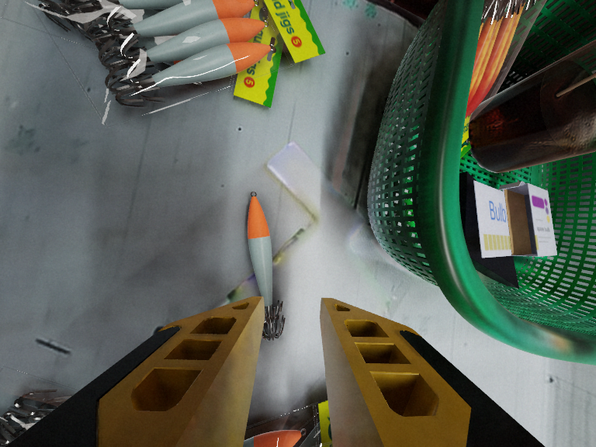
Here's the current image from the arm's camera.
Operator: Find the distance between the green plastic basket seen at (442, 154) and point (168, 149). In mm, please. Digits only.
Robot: 169
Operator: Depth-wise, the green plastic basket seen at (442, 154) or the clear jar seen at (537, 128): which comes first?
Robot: green plastic basket
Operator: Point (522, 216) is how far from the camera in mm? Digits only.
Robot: 224
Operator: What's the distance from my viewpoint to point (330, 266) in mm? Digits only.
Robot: 173
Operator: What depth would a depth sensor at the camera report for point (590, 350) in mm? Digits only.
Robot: 108
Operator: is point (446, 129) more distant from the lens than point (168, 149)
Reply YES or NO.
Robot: NO
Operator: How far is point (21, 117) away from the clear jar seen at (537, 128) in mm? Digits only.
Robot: 377
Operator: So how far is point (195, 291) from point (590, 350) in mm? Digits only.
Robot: 239
